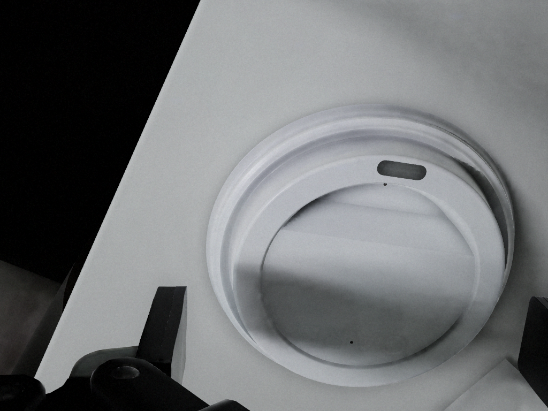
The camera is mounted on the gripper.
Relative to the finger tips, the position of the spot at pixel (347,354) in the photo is lower.
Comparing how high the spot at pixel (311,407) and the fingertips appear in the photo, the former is lower.
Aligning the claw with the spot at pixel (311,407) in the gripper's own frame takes 0.6 cm left and 5.4 cm down.
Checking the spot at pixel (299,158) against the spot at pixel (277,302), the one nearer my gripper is the spot at pixel (277,302).
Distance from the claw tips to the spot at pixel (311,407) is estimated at 6.3 cm.
